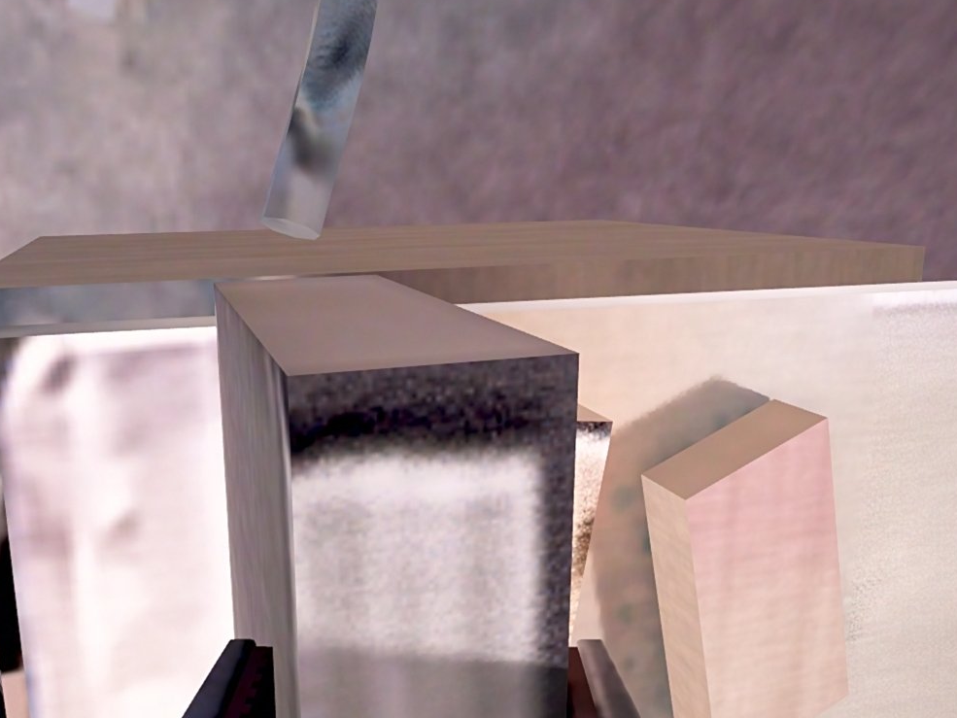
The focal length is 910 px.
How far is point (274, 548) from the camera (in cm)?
13.2
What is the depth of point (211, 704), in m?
0.124
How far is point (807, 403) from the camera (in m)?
0.269
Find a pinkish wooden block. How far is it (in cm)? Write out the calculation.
Pixel: (725, 516)
Endpoints: (658, 600), (840, 576)
Apparent span = sqrt((840 - 658)**2 + (600 - 576)**2) = 184 px
True span ~ 5.1 cm
Depth = focal length * true span / apparent span = 910 * 5.1 / 184 = 25.2 cm
